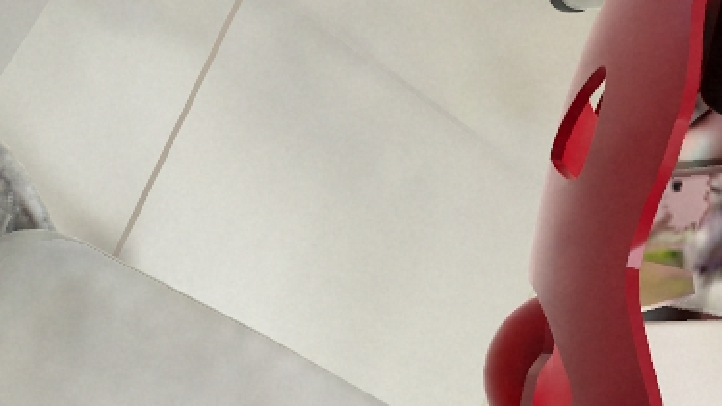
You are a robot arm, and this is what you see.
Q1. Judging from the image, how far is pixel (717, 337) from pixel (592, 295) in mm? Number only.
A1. 114

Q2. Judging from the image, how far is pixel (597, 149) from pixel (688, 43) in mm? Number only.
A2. 23

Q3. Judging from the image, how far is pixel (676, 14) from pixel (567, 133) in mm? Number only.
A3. 45

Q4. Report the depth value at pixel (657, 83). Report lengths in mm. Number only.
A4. 242

